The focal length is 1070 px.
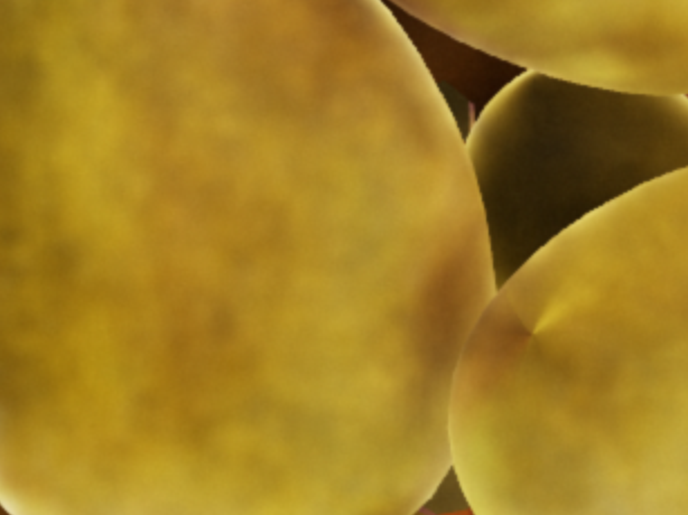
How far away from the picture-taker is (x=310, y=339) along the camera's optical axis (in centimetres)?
7.6

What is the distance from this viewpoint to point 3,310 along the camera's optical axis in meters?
0.076

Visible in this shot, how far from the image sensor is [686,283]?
0.064m

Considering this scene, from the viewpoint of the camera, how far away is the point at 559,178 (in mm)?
99

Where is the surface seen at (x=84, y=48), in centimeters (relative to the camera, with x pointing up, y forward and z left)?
(1.3, 7.3, 1.7)

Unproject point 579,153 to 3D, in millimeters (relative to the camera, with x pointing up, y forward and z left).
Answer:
(9, 98, -22)

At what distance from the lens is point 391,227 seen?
0.256 ft

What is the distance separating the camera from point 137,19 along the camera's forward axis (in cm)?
7.3

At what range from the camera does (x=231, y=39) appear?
7.3cm

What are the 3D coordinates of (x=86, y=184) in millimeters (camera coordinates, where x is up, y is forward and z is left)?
(5, 72, 17)

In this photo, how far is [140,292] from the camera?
2.87 inches

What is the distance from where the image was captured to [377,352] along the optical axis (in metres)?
0.079
